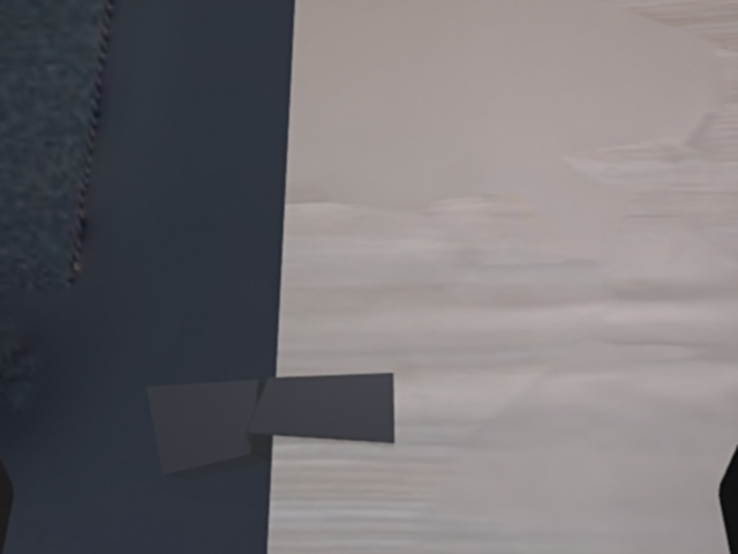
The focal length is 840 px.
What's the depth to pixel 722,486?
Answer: Around 11.7 centimeters
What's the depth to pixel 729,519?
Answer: Around 11.5 centimeters
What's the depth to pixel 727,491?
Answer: Around 11.6 centimeters
